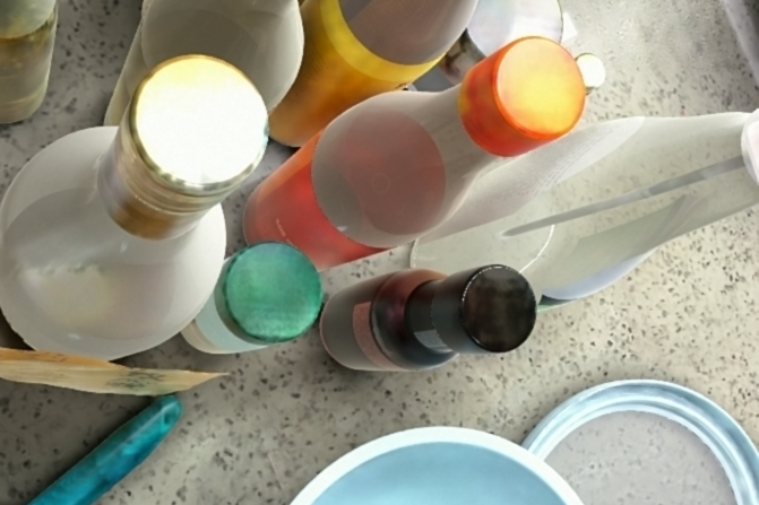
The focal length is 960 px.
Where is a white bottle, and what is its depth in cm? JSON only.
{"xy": [97, 279], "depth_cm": 29.1}
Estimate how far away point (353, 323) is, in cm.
44.6
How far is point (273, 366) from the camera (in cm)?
49.4
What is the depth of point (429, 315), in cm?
38.5
